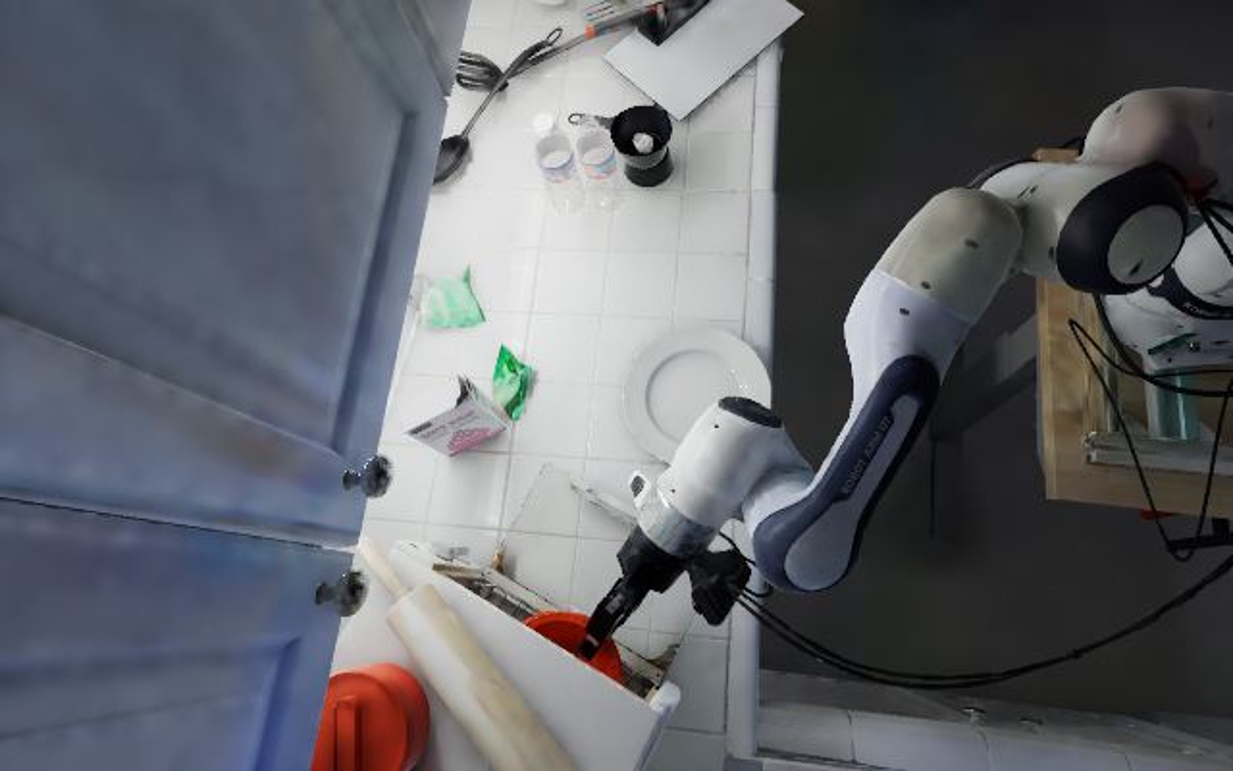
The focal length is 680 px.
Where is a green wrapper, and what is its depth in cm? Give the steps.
Pixel: (444, 301)
Edge pixels: (422, 310), (473, 295)
Apparent size = sqrt((473 - 422)^2 + (310 - 295)^2) = 53 px
Real size ≈ 8.4 cm
Distance from the camera = focal length * real size / apparent size = 680 * 8.4 / 53 = 107.8 cm
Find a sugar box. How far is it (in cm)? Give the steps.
Pixel: (449, 428)
Edge pixels: (413, 437), (490, 399)
Apparent size = sqrt((490 - 413)^2 + (437 - 399)^2) = 86 px
Real size ≈ 11.8 cm
Distance from the camera = focal length * real size / apparent size = 680 * 11.8 / 86 = 93.3 cm
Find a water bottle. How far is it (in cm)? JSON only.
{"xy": [605, 195], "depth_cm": 105.3}
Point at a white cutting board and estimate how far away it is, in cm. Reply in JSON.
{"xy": [729, 22], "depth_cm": 117.8}
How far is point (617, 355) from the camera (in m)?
1.031
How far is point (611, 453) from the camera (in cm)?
98.8
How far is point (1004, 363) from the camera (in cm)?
132.8
